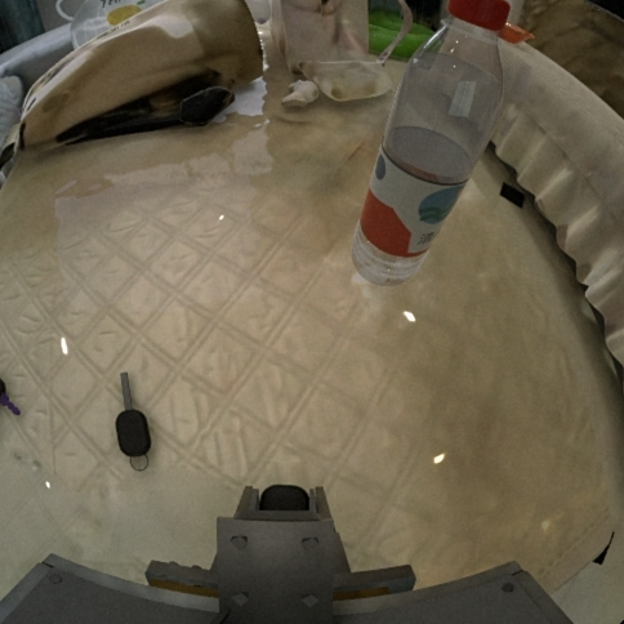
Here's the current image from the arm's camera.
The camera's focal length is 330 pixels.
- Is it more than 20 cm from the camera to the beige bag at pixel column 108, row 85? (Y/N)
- Y.
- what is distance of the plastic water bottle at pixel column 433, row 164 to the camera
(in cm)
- Around 15.7 cm.
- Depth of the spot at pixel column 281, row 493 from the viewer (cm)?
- It's about 15.5 cm away.
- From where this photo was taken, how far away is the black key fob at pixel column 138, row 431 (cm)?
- Approximately 19.9 cm.
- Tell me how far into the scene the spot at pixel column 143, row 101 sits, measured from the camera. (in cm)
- Close to 35.1 cm.
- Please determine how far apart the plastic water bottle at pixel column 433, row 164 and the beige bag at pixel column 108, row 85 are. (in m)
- Close to 0.440 m.
